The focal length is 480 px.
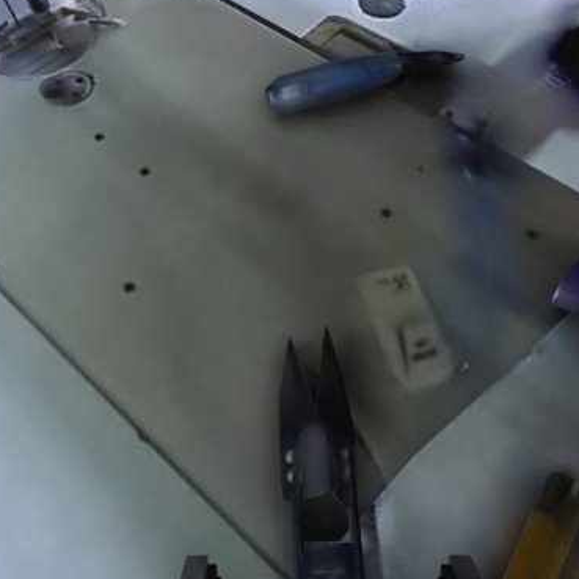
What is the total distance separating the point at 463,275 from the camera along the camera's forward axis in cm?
18.6

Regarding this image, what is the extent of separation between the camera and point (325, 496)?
0.157 meters

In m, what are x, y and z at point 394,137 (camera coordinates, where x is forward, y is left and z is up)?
(0.212, -0.047, 0.070)

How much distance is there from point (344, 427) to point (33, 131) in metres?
0.182

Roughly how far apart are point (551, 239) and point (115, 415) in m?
0.175

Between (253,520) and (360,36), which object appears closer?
(253,520)

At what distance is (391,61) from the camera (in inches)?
8.36

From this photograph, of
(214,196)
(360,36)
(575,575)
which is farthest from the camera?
(360,36)

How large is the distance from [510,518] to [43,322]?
0.164 m

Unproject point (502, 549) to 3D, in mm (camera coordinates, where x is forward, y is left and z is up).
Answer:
(150, -61, -72)

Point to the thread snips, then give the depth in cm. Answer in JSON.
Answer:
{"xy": [302, 427], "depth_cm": 15.8}

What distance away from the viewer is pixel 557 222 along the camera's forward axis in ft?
0.644

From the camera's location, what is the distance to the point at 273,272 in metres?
0.185

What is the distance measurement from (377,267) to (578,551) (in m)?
0.102

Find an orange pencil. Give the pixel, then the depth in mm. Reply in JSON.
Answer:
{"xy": [537, 553], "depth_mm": 142}

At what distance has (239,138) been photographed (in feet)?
0.688

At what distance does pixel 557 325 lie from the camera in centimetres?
17.7

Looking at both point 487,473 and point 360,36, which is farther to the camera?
point 360,36

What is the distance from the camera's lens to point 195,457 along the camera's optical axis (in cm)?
16.0
